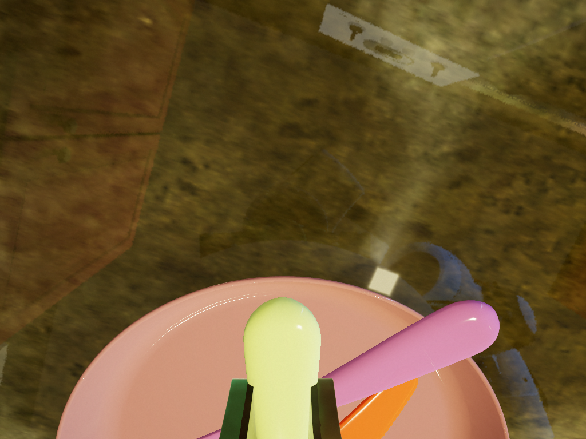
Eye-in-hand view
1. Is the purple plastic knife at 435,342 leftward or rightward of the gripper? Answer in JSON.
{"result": "right"}
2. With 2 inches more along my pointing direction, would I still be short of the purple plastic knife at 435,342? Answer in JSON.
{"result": false}
